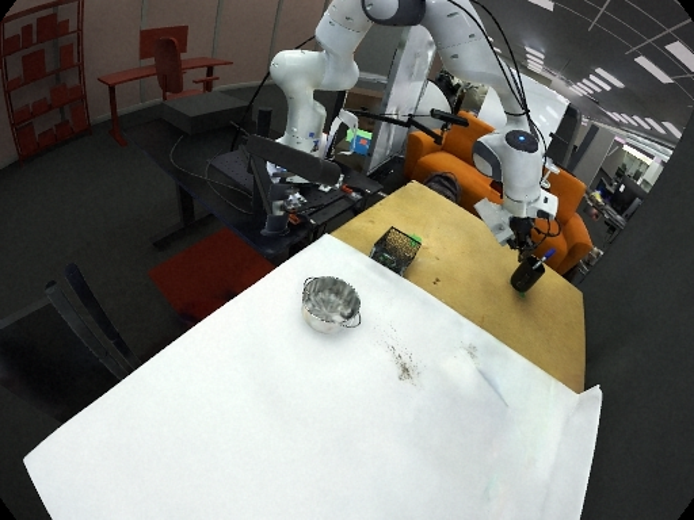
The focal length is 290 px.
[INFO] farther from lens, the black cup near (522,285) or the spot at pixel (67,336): The black cup near (522,285)
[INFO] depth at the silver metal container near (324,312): 62 cm
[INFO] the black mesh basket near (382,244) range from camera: 84 cm
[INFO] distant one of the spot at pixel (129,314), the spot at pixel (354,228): The spot at pixel (129,314)
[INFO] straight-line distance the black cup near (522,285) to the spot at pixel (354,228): 55 cm
